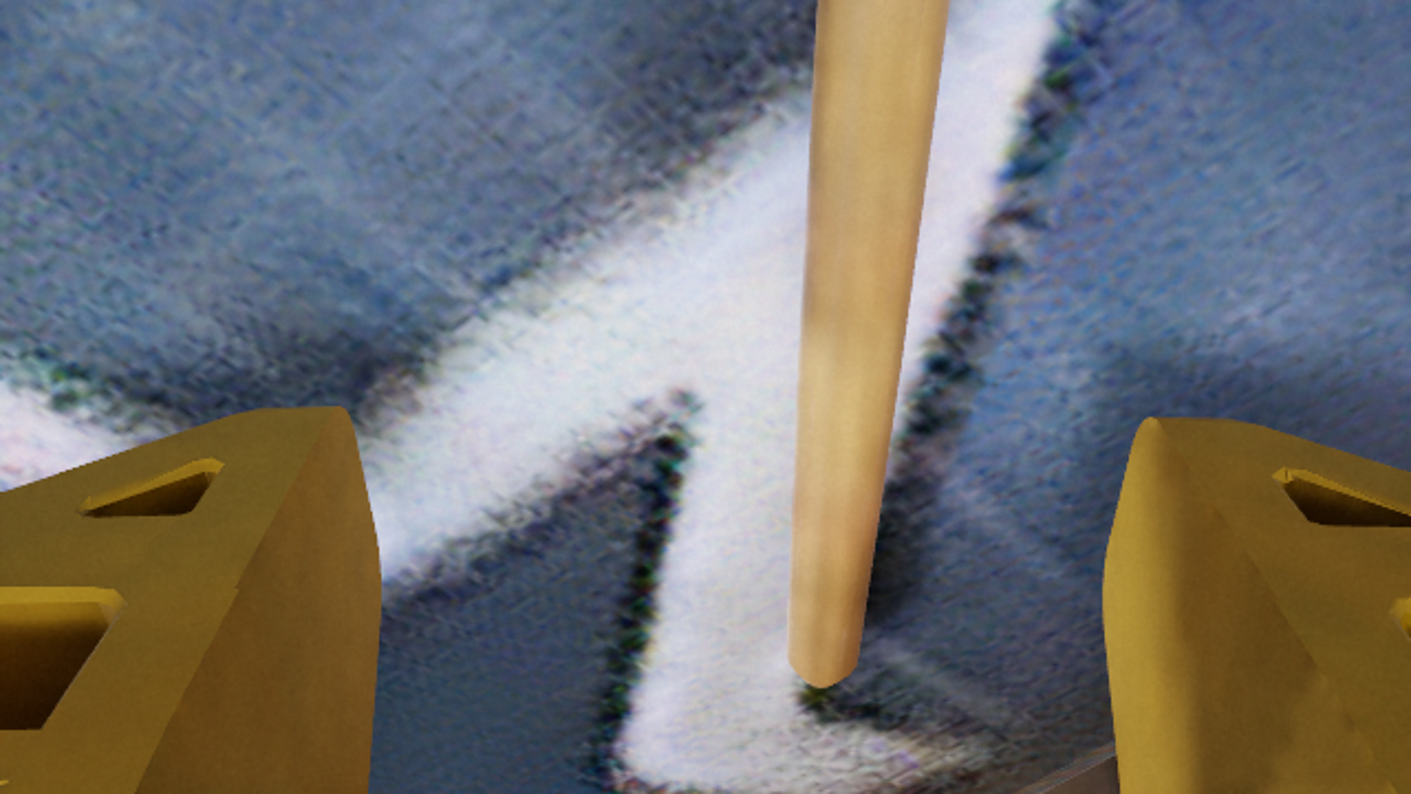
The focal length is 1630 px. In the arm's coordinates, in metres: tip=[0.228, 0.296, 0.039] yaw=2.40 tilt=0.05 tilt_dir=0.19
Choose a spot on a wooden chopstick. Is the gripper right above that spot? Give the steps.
Wooden chopstick: at (869, 195)
Going straight down, the gripper lands at: (743, 343)
Offset right in the image ≈ 0.006 m
Offset up in the image ≈ 0.017 m
Image right, in the arm's axes = (cos(yaw), sin(yaw)) = (cos(2.40), sin(2.40)) = (-0.737, 0.675)
Image up, in the arm's axes = (-sin(yaw), cos(yaw)) = (-0.675, -0.737)
Move = offset right * image right + offset up * image up = 0.006 * (-0.737, 0.675) + 0.017 * (-0.675, -0.737) = (-0.016, -0.008) m
Target = tip + move = (0.228, 0.296) + (-0.016, -0.008) = (0.212, 0.288) m
Length of the move = sqrt((-0.016)^2 + (-0.008)^2) = 0.018 m
Lined up (within 0.02 m)? 0.018 < 0.02, so yes
